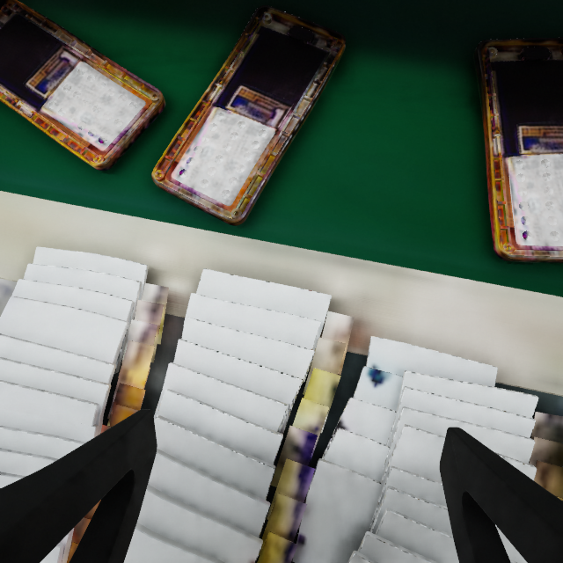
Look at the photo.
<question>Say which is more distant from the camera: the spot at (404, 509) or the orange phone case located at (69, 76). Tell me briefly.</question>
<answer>The orange phone case located at (69, 76), by depth.</answer>
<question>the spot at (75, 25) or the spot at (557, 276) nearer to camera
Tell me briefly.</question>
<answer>That would be the spot at (557, 276).</answer>
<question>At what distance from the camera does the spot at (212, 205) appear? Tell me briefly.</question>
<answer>Its depth is about 21.0 cm.</answer>
